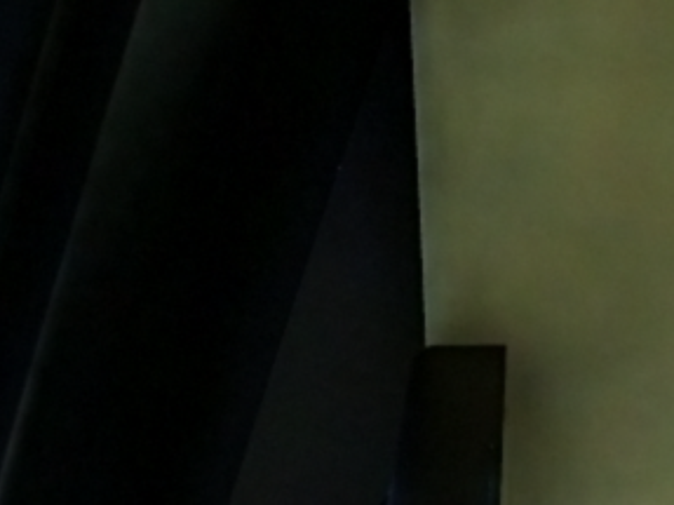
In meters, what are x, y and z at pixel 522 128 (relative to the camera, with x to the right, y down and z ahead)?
(0.013, -0.009, 0.150)

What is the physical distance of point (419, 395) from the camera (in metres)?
0.149

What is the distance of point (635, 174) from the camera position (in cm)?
15.0

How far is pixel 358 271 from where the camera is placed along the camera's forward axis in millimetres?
184

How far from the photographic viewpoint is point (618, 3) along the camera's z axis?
0.146 metres

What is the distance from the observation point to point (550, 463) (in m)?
0.159

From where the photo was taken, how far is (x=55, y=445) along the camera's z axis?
16.0 cm

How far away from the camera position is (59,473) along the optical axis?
0.538 feet

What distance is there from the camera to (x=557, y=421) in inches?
6.21

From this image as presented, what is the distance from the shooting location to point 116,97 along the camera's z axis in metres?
0.140

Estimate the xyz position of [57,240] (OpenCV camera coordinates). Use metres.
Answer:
(-0.018, -0.001, 0.143)

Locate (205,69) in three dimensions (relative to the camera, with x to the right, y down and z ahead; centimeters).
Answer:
(-0.9, -1.3, 15.6)

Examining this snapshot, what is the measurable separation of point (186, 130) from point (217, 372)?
3.5 centimetres
